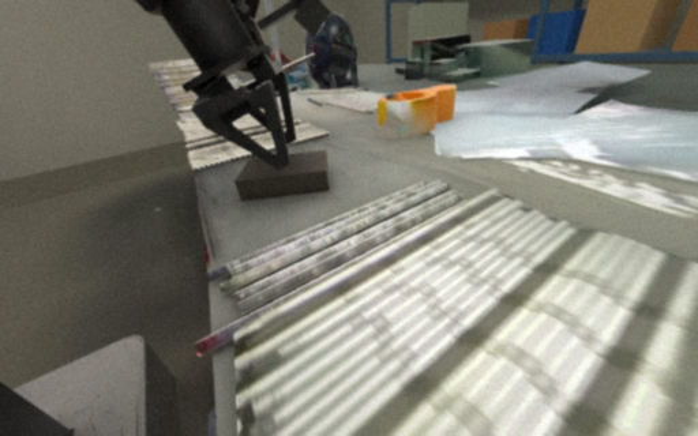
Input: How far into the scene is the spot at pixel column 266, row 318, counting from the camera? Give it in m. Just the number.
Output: 0.152
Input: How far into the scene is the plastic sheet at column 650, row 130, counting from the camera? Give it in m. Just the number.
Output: 0.367
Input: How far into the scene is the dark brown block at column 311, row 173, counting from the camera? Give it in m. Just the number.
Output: 0.296
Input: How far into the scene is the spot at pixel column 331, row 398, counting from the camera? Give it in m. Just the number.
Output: 0.114
